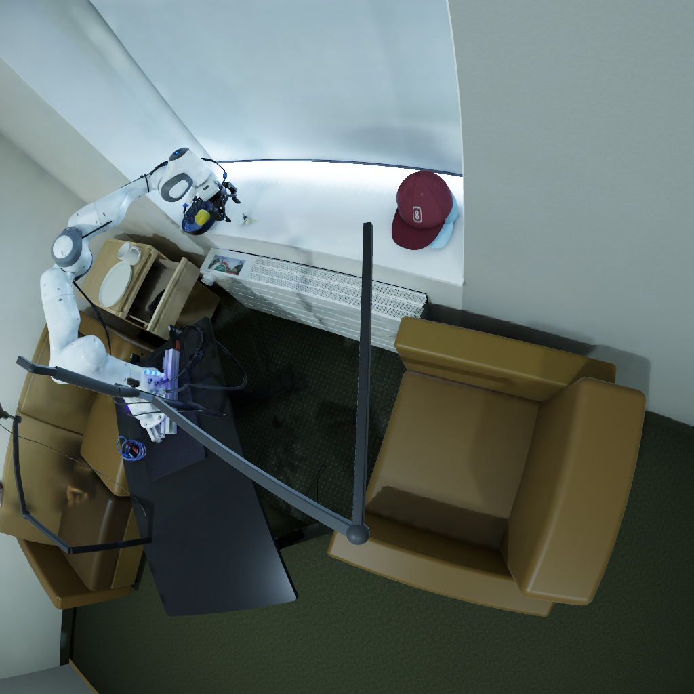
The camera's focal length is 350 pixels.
The white plate at <109, 291> is at a depth of 1498 mm.
For the surface at <179, 261> versus the surface at <583, 374>, closer to the camera is the surface at <583, 374>.
Given the surface at <194, 277> and the surface at <536, 50>, the farther one from the lens is the surface at <194, 277>.
